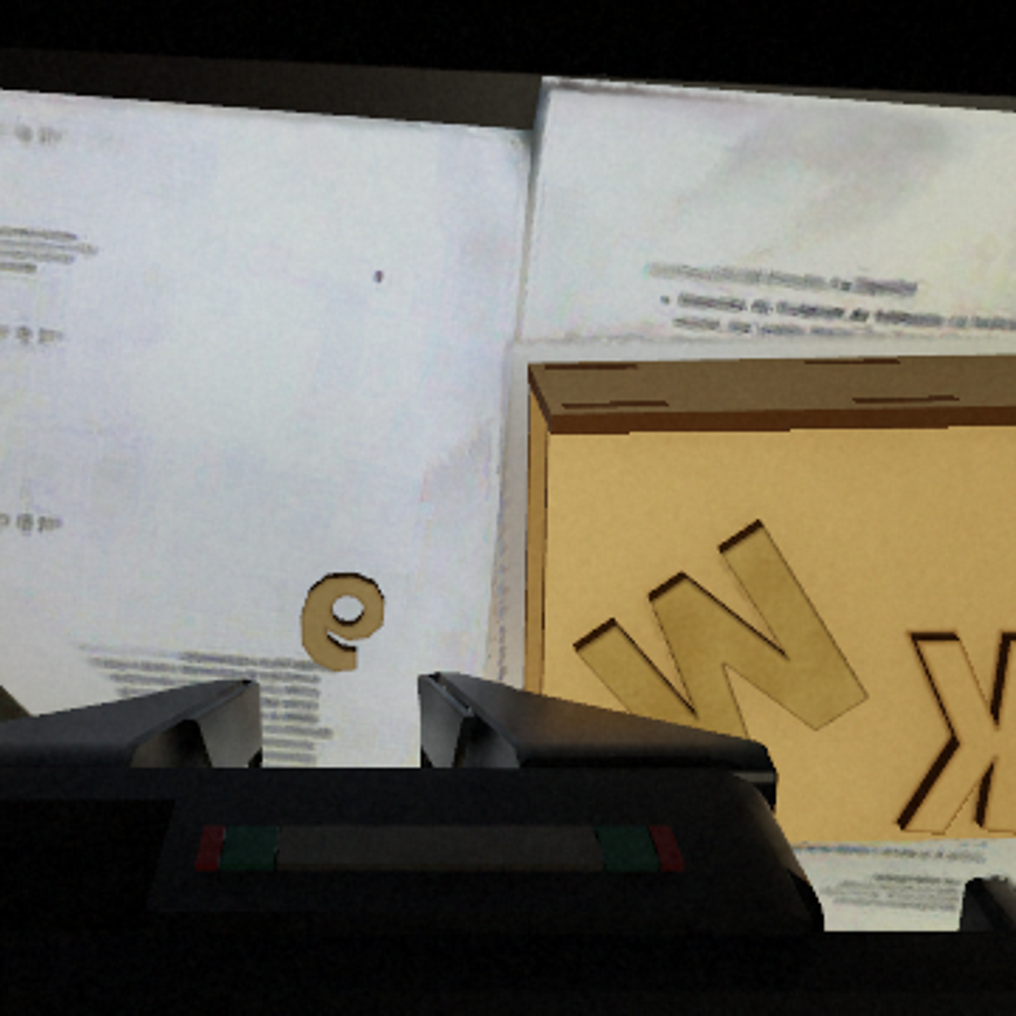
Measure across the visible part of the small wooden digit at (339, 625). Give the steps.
Physical size: about 1.7 cm
Edges: (325, 668), (357, 573)
Size in the image = sqrt((357 - 325)^2 + (668 - 573)^2) = 100 px
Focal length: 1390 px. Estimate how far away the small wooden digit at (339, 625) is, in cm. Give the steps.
Distance = focal length * physical size / size in the image = 1390 * 1.7 / 100 = 23.6 cm
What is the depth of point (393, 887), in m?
0.092
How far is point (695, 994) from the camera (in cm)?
8.5
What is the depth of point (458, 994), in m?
0.085
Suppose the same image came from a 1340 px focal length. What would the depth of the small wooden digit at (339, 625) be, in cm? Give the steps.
Distance = focal length * physical size / size in the image = 1340 * 1.7 / 100 = 22.8 cm
